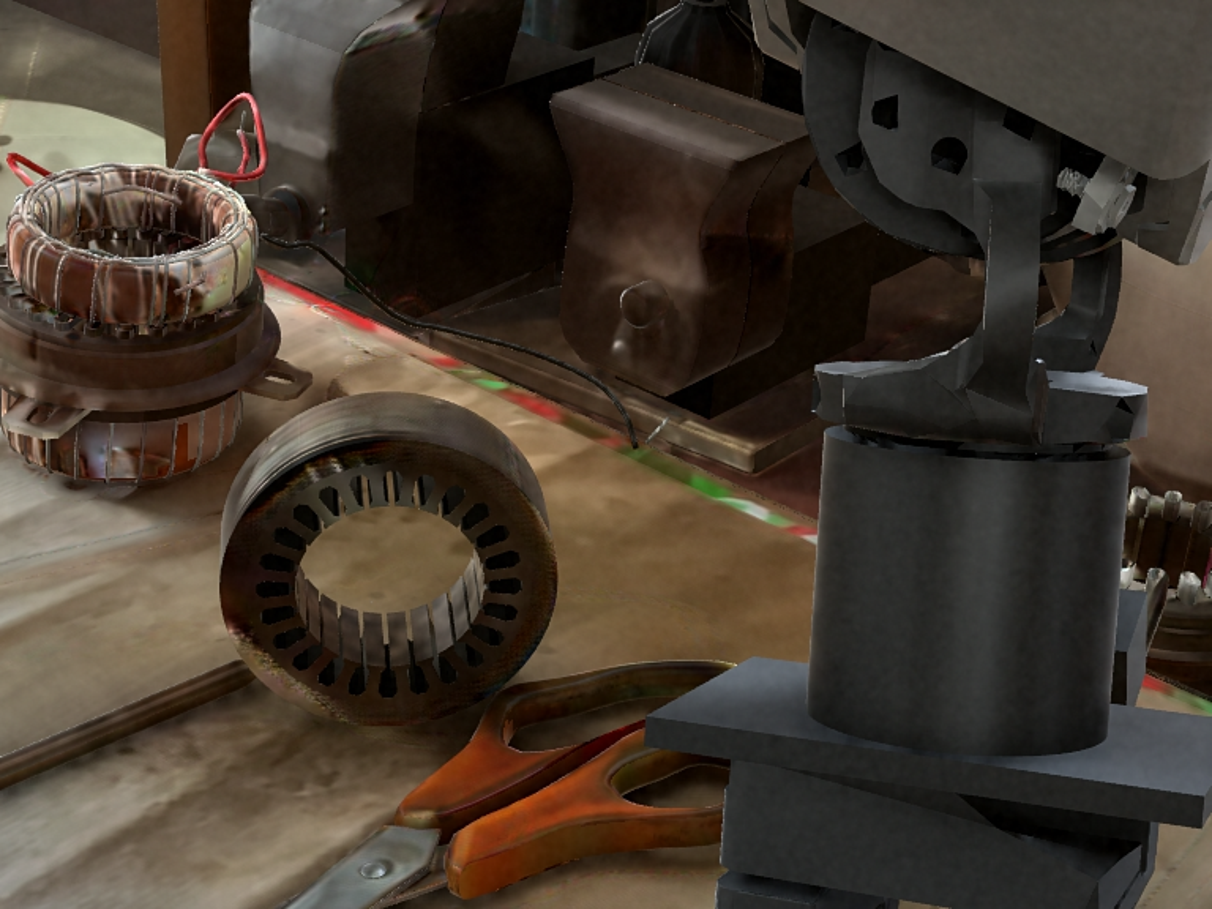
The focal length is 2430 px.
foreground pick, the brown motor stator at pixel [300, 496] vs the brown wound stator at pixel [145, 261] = the brown motor stator
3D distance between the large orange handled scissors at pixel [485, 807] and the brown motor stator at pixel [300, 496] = 10.1 centimeters
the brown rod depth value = 69.8 centimeters
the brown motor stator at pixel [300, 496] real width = 9.6 centimeters
